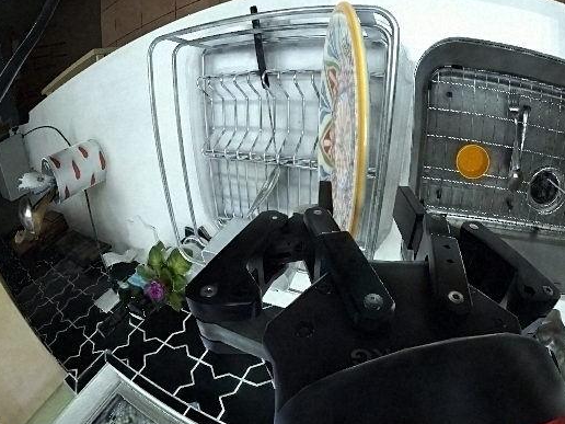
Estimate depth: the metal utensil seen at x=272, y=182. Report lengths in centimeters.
39.8cm

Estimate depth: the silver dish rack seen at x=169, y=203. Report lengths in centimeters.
44.2cm

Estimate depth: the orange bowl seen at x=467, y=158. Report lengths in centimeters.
50.6cm

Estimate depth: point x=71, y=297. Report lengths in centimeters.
70.1cm

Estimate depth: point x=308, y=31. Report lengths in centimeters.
34.7cm

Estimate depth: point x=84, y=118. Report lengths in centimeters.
68.0cm

